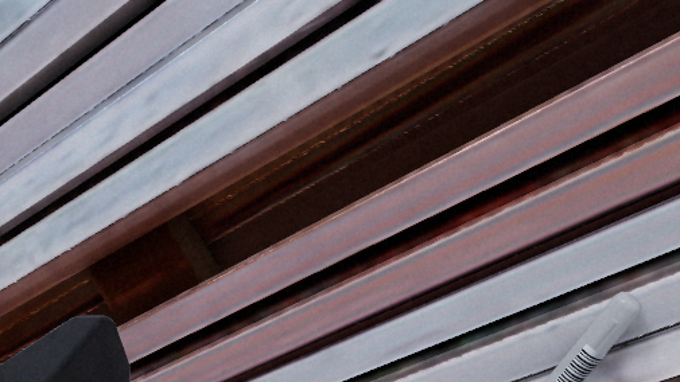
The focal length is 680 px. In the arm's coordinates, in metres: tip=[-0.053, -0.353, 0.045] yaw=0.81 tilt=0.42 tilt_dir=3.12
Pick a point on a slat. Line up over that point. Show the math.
Slat: at (529, 202)
Spot straight below the gripper: (570, 164)
Gap right in the picture: about -0.010 m
Gap up in the picture: about -0.010 m
Picture right, in the arm's axes = (cos(yaw), sin(yaw)) = (cos(0.81), sin(0.81)) = (0.689, 0.724)
Picture up, in the arm's axes = (-sin(yaw), cos(yaw)) = (-0.724, 0.689)
Move = gap right * picture right + gap up * picture up = -0.010 * (0.689, 0.724) + (-0.010) * (-0.724, 0.689) = (0.000, -0.014) m
New position = tip + move = (-0.053, -0.353) + (0.000, -0.014) = (-0.053, -0.367) m
Distance to move = sqrt(0.000^2 + (-0.014)^2) = 0.014 m
Lined up to begin with (within 0.02 m)? 0.014 < 0.02, so yes
